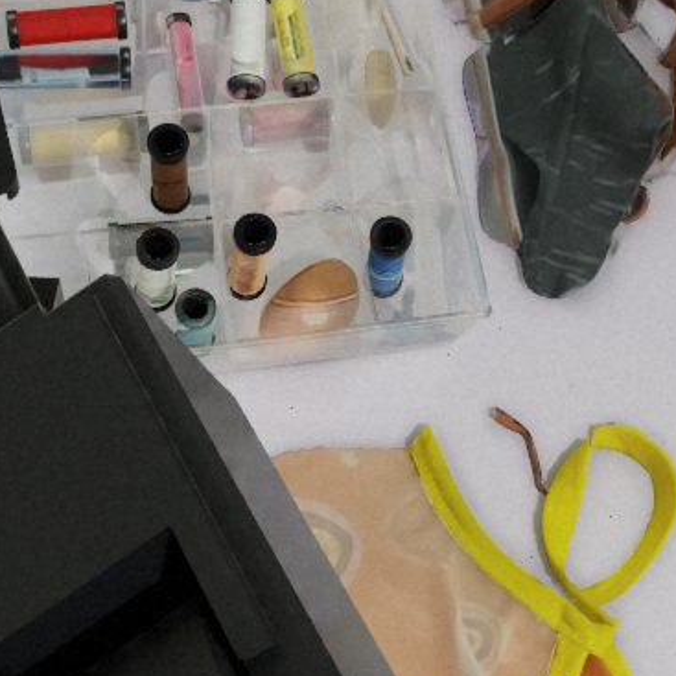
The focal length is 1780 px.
Prompt: Looking at the dark grey fabric scrap at <590, 122>, how wide is it?
Response: 4.0 inches

Prompt: Kindly provide the distance between the dark grey fabric scrap at <590, 122> and the red cylinder at <37, 26>.
Response: 10.3 inches

